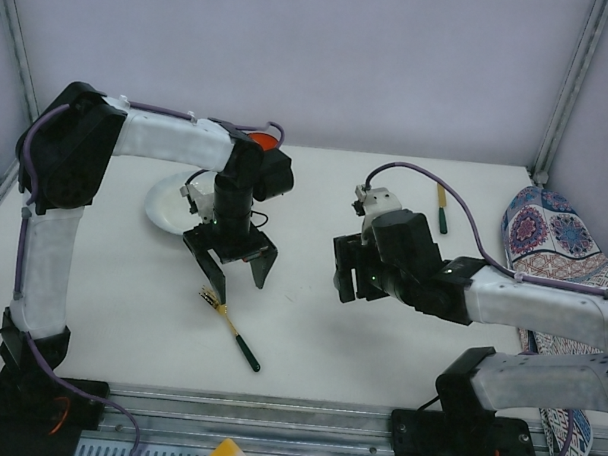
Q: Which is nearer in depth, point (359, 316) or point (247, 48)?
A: Going with point (359, 316).
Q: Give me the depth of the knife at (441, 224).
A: 1.30 metres or so.
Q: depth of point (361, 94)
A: I'd say 1.46 metres.
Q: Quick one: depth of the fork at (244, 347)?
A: The fork at (244, 347) sits about 1.01 metres away.
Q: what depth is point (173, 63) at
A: About 1.43 metres from the camera.
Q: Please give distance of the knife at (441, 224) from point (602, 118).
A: My estimate is 0.38 metres.
